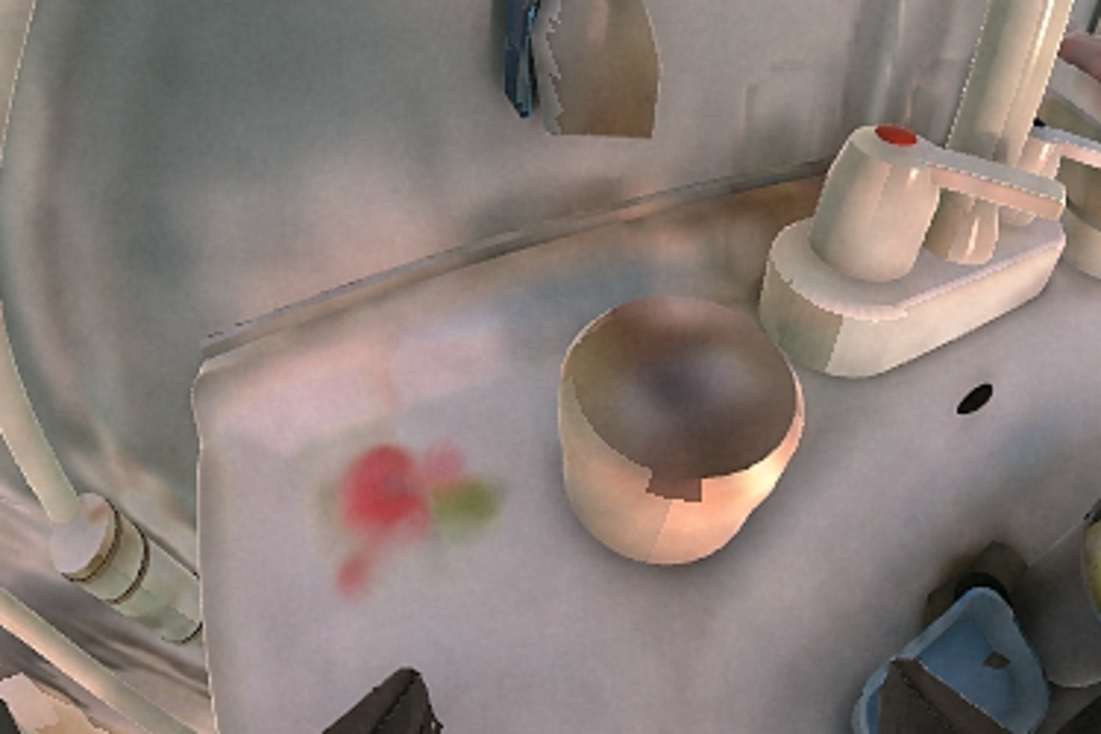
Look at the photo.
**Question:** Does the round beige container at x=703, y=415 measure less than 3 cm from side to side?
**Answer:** no

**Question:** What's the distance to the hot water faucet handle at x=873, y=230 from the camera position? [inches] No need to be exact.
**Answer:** about 7 in

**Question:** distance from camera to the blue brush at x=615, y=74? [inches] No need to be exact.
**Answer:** about 6 in

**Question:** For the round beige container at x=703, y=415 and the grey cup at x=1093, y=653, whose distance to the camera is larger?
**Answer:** the grey cup

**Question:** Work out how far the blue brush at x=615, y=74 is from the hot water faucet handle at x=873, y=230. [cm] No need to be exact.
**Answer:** about 9 cm

